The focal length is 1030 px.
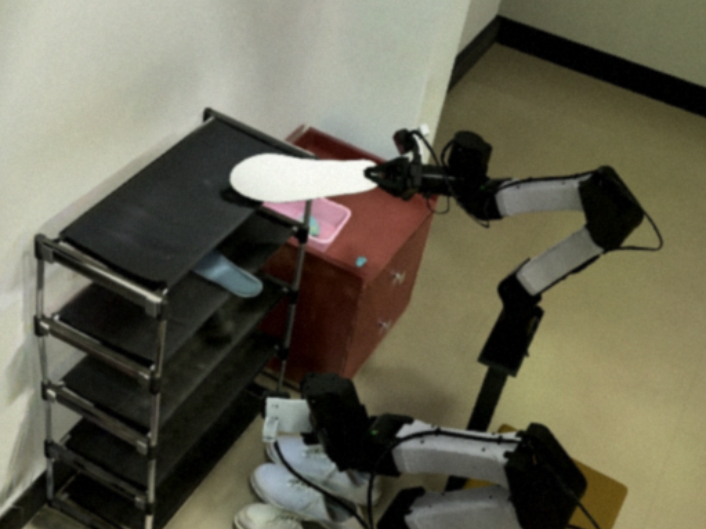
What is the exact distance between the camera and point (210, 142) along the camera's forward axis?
2078 millimetres

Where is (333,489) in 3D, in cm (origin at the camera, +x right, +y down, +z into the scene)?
(-4.4, 51.6, 236.7)

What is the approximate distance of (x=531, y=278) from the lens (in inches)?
75.88

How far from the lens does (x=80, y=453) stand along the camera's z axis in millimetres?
2118

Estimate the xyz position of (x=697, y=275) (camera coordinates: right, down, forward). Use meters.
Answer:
(1.101, 0.035, 3.297)

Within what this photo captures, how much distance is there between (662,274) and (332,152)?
121.8 centimetres

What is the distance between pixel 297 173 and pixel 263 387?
0.813 m

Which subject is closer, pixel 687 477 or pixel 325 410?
pixel 325 410

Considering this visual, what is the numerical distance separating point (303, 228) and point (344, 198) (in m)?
0.406

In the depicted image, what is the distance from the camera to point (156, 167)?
1975mm

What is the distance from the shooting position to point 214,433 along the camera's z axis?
2.442 m

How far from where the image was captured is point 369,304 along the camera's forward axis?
2.457m

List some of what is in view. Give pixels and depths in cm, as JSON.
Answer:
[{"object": "maroon cabinet drawer", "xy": [388, 312], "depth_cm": 269.7}, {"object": "black shoe rack", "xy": [147, 358], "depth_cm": 185.7}, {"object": "blue-grey insole", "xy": [246, 282], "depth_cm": 203.4}]

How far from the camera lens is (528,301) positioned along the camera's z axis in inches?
76.94

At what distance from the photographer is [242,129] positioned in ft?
7.009

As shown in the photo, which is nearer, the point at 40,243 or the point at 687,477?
the point at 40,243

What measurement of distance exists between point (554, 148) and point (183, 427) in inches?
80.35

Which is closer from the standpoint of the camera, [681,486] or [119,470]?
[119,470]
